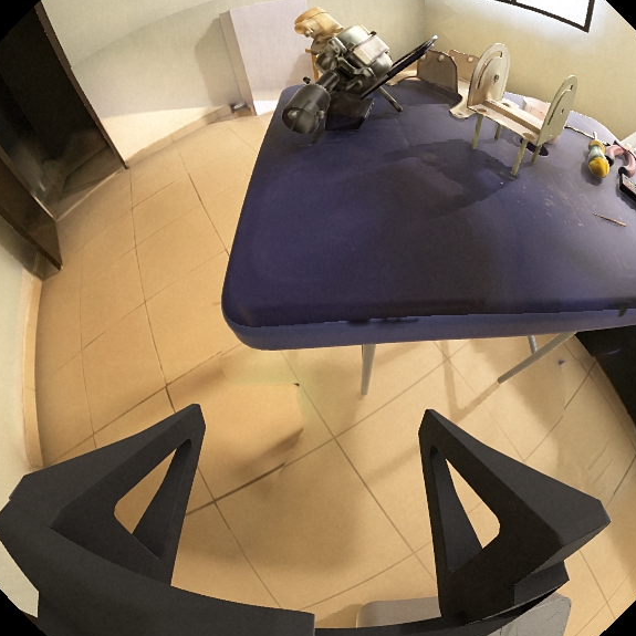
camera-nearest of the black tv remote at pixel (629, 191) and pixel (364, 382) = black tv remote at pixel (629, 191)
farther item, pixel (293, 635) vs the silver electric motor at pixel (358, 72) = silver electric motor at pixel (358, 72)
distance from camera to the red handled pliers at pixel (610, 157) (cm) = 21
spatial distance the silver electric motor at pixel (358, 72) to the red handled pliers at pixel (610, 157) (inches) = 14
